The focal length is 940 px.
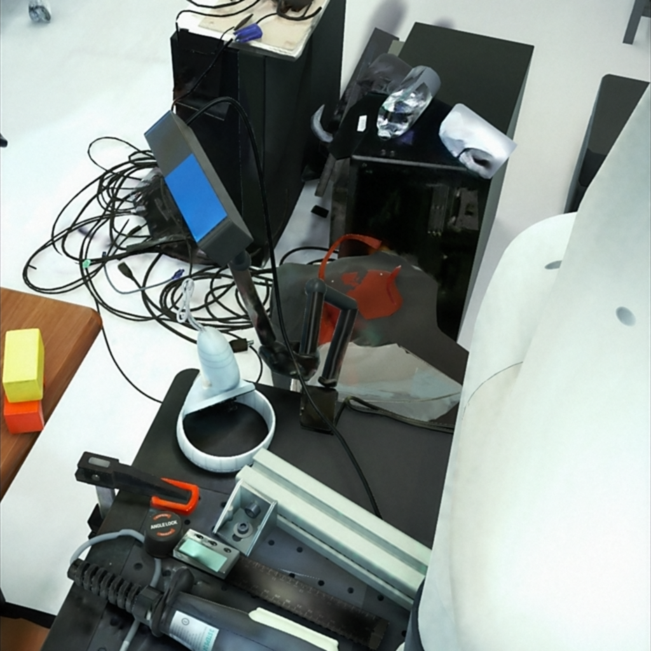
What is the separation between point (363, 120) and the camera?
1.69 meters

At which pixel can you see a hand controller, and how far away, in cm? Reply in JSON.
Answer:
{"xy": [215, 390], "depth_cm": 86.7}

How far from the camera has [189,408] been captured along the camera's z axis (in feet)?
2.88

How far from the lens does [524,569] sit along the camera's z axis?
34.1cm

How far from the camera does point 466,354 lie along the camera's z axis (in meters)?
1.69

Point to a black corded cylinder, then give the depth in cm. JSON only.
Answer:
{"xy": [183, 626], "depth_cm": 72.7}

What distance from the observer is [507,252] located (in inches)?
19.40

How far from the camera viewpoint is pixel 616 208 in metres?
0.32

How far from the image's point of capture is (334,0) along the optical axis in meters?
2.09

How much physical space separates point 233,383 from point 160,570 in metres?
0.18

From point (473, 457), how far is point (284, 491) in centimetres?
43.1

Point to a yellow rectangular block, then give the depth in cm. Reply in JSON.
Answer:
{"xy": [28, 366], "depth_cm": 81.6}

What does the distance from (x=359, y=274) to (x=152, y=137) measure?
0.88 metres

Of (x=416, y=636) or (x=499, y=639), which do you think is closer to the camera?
(x=499, y=639)

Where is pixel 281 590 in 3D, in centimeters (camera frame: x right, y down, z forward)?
(-3.6, 21.8, 77.5)

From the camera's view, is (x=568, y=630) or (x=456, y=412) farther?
(x=456, y=412)

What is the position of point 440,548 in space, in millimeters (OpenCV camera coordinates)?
(62, 121, 513)

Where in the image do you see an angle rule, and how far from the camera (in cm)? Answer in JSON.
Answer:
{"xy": [246, 570], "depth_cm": 78.6}

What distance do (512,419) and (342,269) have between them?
131.7cm

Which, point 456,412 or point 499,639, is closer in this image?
point 499,639

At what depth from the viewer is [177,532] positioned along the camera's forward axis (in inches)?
30.93
